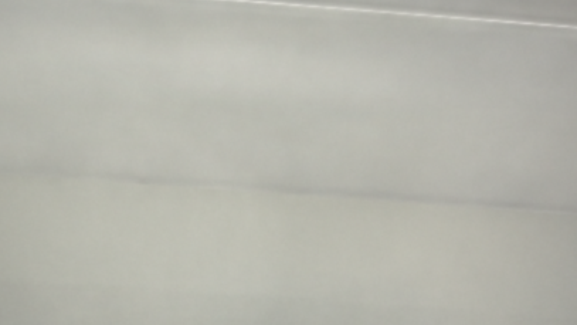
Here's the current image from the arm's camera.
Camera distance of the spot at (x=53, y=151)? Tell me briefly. I'd estimate 29.8 cm.
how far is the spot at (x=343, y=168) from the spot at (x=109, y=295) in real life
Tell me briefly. Roughly 9.0 cm.
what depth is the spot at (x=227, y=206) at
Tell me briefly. The camera is 31.8 cm from the spot at (x=227, y=206).
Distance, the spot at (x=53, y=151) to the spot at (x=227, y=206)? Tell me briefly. Approximately 6.4 cm.
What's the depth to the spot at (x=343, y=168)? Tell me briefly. Somewhere near 30.6 cm.
